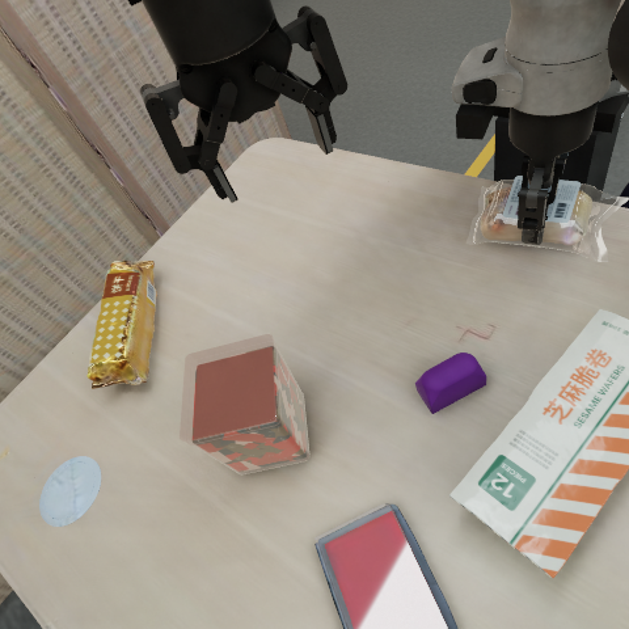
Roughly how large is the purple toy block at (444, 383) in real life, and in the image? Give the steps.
True span ≈ 6.5 cm
Edges: (420, 397), (479, 365)
Span in pixels = √((479 - 420)² + (397 - 365)²) = 67 px
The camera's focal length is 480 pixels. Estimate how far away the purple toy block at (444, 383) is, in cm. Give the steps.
Distance from the camera = focal length · true span / span in pixels = 480 · 6.5 / 67 = 46.6 cm
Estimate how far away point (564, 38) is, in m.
0.366
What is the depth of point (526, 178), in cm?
49.8
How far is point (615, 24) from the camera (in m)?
0.291
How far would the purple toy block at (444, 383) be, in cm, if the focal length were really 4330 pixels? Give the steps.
Distance from the camera = focal length · true span / span in pixels = 4330 · 6.5 / 67 = 420.1 cm
